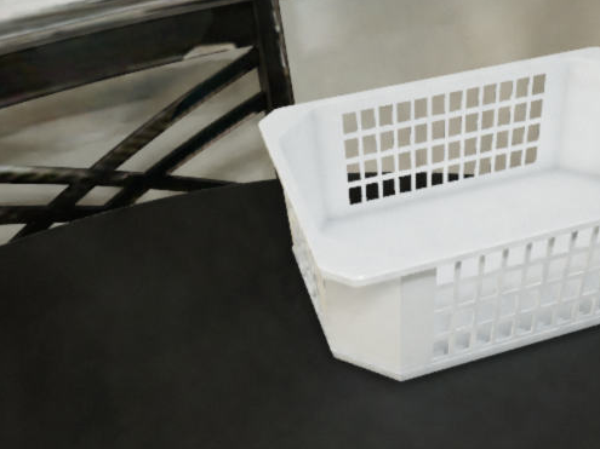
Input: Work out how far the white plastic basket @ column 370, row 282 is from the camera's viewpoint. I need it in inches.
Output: The camera is 12.8 inches from the white plastic basket @ column 370, row 282.
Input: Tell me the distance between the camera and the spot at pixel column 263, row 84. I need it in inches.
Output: Roughly 28.5 inches from the viewpoint.
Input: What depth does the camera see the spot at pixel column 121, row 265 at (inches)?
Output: Maybe 20.3 inches.
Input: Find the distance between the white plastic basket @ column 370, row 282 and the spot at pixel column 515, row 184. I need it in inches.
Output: It's about 10.5 inches.
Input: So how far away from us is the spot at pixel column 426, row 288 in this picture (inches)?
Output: The camera is 13.8 inches from the spot at pixel column 426, row 288.
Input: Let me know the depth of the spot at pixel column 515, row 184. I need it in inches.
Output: About 21.3 inches from the camera.
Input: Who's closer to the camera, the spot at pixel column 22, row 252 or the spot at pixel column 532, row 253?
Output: The spot at pixel column 532, row 253 is closer.
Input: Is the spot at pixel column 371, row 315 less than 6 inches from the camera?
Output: No
